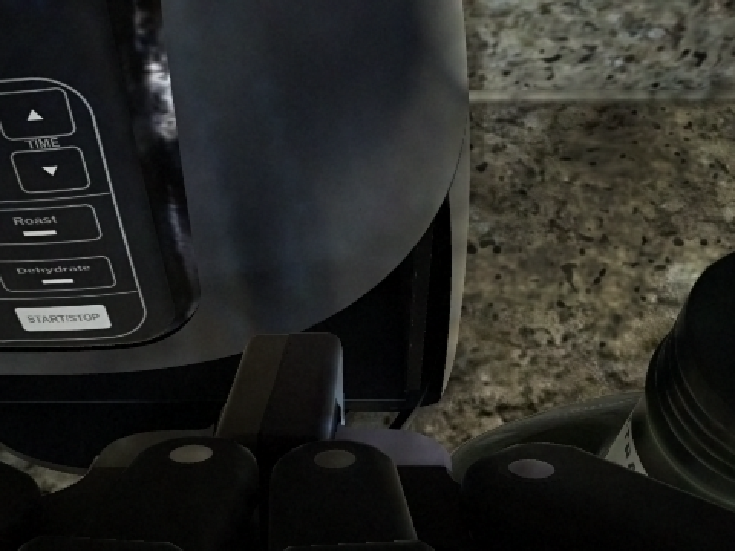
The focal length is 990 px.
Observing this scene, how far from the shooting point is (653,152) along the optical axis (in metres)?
0.55

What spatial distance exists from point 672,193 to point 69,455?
337mm

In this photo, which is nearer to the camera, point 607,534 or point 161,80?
point 607,534

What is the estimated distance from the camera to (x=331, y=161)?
250mm

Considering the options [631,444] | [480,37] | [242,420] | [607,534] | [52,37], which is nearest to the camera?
[607,534]

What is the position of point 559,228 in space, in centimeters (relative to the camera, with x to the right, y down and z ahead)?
(10.2, -2.5, 52.2)

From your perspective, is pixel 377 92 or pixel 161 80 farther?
pixel 377 92

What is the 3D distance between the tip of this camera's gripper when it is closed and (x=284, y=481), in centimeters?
5.1

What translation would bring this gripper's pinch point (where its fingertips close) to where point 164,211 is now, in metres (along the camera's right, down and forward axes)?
(-0.039, -0.034, 0.099)

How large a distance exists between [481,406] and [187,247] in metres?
0.25

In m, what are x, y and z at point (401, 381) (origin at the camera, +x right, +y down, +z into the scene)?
(0.016, 0.049, 0.451)

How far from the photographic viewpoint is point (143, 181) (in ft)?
0.74

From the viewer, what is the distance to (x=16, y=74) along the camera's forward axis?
200 millimetres

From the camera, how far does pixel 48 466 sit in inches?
17.37

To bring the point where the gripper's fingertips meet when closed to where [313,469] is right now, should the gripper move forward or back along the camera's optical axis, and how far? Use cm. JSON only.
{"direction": "back", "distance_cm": 4.9}

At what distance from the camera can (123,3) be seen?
0.645 feet

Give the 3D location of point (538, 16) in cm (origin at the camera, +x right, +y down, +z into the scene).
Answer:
(9.2, -14.0, 53.2)

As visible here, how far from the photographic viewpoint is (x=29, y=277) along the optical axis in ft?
0.80

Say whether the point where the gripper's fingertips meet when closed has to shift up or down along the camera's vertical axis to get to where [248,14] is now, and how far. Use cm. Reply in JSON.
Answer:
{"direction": "up", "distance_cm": 7.4}

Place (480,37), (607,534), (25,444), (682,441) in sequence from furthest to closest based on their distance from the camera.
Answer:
(480,37) > (25,444) > (682,441) > (607,534)

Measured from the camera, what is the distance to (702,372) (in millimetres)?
129

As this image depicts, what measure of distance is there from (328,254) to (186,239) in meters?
0.04

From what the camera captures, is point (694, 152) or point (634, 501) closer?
point (634, 501)

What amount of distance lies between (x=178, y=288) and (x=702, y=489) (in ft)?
0.50

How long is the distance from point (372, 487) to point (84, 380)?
38.8 cm

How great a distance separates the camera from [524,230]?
20.52 inches

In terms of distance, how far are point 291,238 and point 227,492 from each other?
0.18 m
